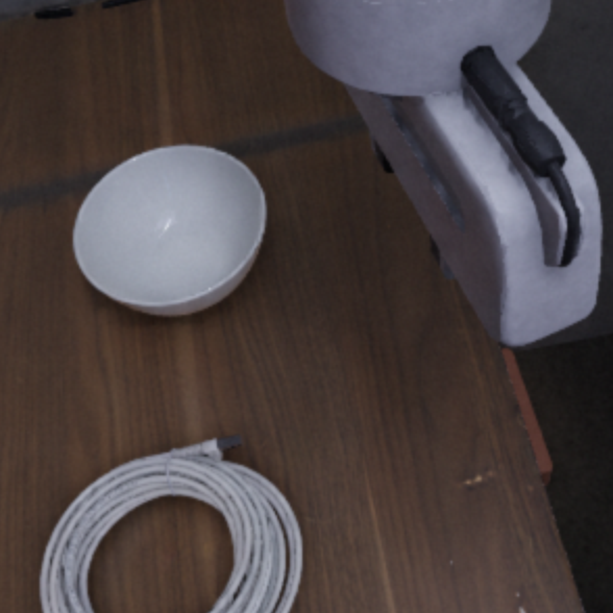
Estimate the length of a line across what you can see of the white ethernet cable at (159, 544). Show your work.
True span ≈ 16.1 cm
Endpoints: (48, 544), (302, 544)
Span in pixels = 302 - 48 = 254 px
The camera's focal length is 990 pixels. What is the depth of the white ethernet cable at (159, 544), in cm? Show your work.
Depth = focal length × true span / span in pixels = 990 × 16.1 / 254 = 62.8 cm
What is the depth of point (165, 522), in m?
0.65
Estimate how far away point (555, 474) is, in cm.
150.9
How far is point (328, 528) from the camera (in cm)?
63.0
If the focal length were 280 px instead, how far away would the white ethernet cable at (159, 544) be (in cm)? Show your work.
Depth = focal length × true span / span in pixels = 280 × 16.1 / 254 = 17.7 cm
